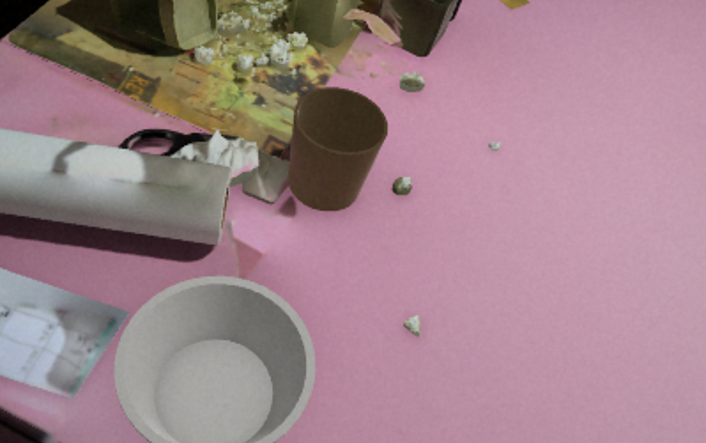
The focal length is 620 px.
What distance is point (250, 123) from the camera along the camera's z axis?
2.090 feet

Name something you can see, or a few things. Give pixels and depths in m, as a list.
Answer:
- dark square container (423, 11): 0.723 m
- brown cup (338, 126): 0.602 m
- white paper towel roll (16, 185): 0.471 m
- white tub (176, 364): 0.466 m
- grey-green square container (167, 0): 0.612 m

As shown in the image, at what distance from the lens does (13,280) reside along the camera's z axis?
1.569 feet

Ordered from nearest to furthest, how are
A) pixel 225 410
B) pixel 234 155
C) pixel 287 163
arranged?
pixel 225 410, pixel 234 155, pixel 287 163

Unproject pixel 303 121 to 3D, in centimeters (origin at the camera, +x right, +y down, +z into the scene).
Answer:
(-4.6, -9.3, 57.7)

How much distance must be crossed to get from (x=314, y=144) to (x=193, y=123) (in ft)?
0.537

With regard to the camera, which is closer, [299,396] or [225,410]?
[299,396]

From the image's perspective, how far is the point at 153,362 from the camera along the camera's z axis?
447 mm

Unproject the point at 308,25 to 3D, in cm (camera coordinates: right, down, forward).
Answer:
(-5.2, -22.9, 73.1)

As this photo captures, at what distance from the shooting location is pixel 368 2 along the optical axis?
817 millimetres

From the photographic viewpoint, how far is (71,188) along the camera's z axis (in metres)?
0.476

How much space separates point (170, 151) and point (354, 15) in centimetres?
29.1

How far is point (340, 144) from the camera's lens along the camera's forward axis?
61.7 cm

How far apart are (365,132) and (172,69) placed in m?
0.229

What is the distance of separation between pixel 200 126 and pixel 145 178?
5.77 inches

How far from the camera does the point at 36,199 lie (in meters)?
0.476

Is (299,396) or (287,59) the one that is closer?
(299,396)

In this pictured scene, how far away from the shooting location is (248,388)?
0.467 m
